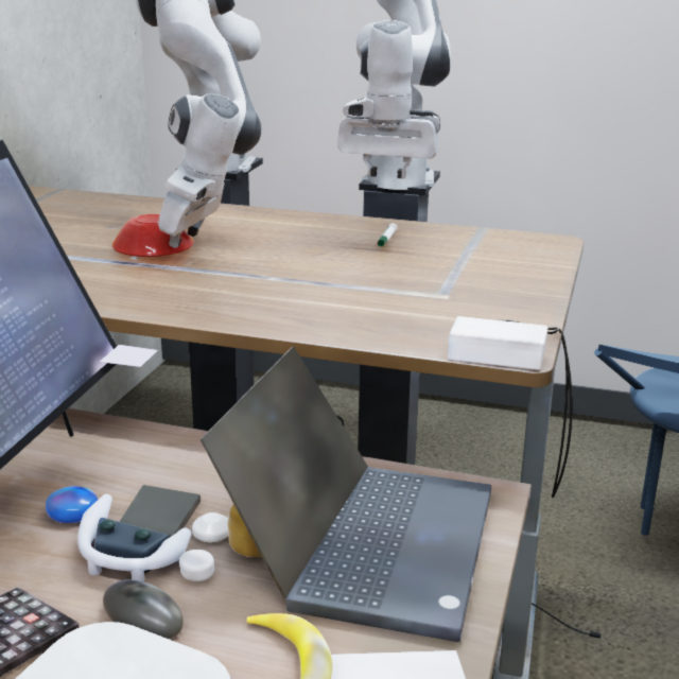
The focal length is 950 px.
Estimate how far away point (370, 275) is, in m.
1.788
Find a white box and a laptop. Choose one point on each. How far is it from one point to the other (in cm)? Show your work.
White box: pixel (469, 332), depth ≈ 141.6 cm
Laptop: pixel (338, 518), depth ≈ 131.1 cm
Offset in the image plane ≈ 32.2 cm
Depth offset = 141.6 − 131.1 = 10.5 cm
Straight-line distance = √(offset in the image plane² + depth offset²) = √(32.2² + 10.5²) = 33.9 cm
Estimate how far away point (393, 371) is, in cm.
254.9
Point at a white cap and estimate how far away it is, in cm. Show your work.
Position in the image: (190, 570)
Edge pixels: (179, 565), (214, 565)
Span in pixels = 214 − 179 = 35 px
True span ≈ 4.3 cm
Depth = focal length × true span / span in pixels = 950 × 4.3 / 35 = 116.7 cm
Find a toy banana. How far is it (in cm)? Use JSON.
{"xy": [306, 644], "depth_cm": 106.9}
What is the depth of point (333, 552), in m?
1.238
